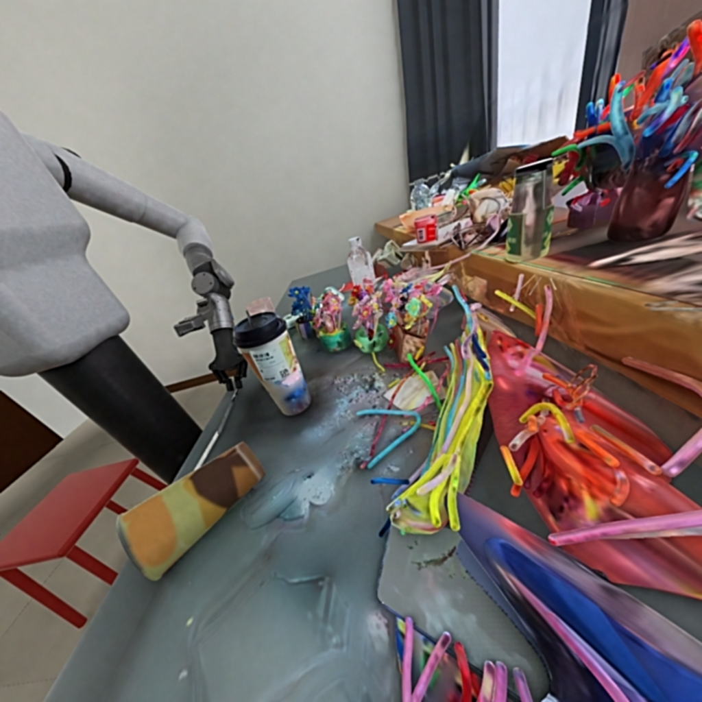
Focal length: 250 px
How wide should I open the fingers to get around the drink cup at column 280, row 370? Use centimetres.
about 6.9 cm
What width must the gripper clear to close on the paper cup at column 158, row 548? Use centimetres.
about 7.3 cm
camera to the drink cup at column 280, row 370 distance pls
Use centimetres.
about 40.7 cm
